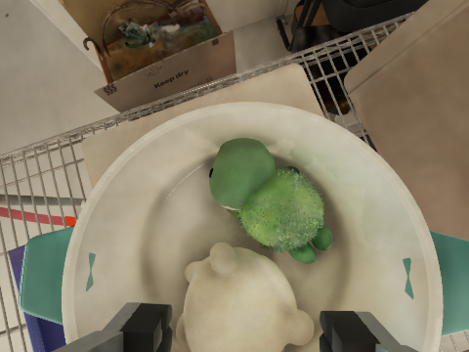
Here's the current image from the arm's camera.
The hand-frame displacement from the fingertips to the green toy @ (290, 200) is 2.1 cm right, 3.9 cm up and 3.0 cm forward.
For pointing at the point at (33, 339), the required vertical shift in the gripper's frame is down.
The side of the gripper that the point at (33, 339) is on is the left.
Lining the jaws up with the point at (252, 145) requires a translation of 0.4 cm right and 6.5 cm up.
